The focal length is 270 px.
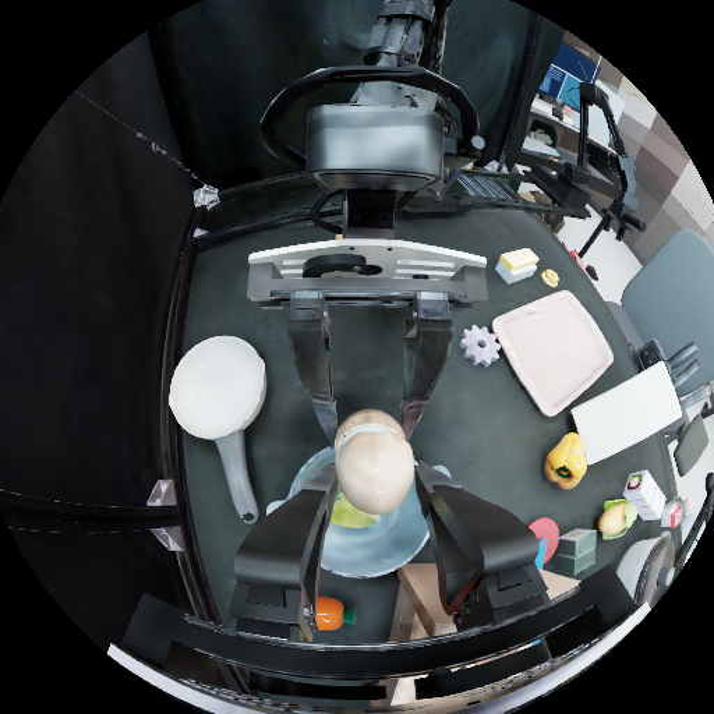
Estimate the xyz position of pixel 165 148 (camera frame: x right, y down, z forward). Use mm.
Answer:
(-336, -365, 279)

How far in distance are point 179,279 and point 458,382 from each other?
42.3 cm

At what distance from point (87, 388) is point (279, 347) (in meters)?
0.218

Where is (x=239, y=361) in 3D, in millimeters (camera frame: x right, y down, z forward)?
(-139, 6, 296)

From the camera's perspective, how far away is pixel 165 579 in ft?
0.478

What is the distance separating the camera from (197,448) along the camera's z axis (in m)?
0.251

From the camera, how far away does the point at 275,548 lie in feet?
0.202

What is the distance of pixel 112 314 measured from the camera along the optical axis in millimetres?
190

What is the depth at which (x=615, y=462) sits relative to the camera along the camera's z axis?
0.233 meters

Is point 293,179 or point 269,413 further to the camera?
point 293,179

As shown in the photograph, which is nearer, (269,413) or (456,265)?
(456,265)

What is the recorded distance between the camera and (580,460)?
19.5cm

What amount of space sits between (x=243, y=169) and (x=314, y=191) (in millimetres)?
182

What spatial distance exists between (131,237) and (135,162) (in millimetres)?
124

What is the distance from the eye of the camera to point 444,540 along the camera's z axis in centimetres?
9.3

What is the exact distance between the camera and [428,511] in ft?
0.358

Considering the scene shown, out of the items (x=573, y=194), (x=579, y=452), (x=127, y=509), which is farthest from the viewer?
(x=573, y=194)

